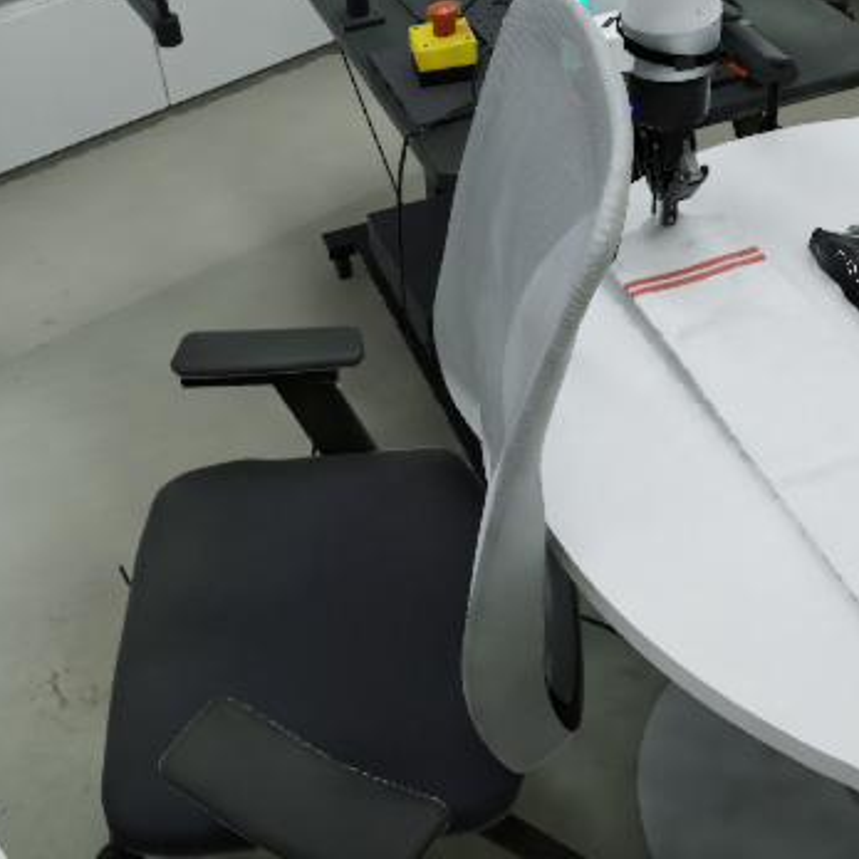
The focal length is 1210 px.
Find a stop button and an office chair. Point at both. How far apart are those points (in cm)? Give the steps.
Stop button: at (451, 53), depth ~ 148.7 cm
Office chair: at (293, 639), depth ~ 127.6 cm
Offset across the image ~ 70.1 cm
Depth offset = 148.7 - 127.6 = 21.1 cm
Straight-line distance = sqrt(offset across the image**2 + depth offset**2) = sqrt(70.1**2 + 21.1**2) = 73.2 cm
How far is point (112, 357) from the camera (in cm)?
242.9
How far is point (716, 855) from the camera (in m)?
1.52
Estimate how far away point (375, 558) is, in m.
1.34
